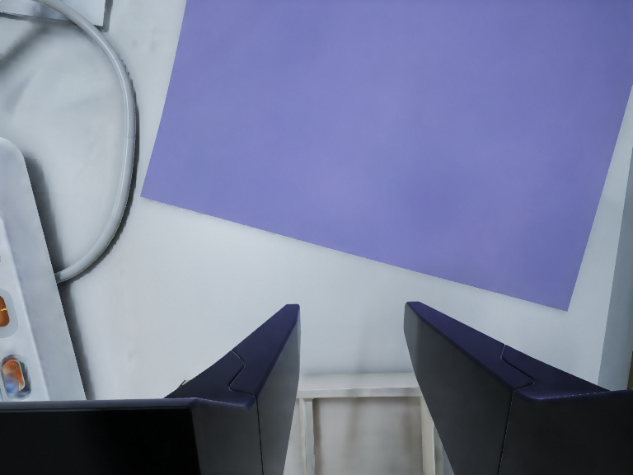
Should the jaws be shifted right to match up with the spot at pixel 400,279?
yes
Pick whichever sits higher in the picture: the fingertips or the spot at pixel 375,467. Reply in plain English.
The fingertips are higher in the picture.
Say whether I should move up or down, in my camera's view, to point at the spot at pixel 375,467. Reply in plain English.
Down.
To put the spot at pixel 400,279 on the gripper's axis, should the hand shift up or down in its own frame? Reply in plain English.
To aim directly at the spot at pixel 400,279, the end effector must shift, in its own frame, down.
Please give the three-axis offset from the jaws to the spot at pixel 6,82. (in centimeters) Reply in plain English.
That's 23.8 cm left, 8.8 cm up and 18.9 cm forward.
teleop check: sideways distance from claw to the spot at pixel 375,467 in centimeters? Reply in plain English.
About 3.3 cm right.
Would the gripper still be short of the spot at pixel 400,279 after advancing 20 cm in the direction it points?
no
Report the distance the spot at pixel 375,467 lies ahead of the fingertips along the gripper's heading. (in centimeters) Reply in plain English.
Something like 10.1 cm.
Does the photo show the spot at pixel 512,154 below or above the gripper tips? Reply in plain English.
The spot at pixel 512,154 appears above the gripper tips in the photo.
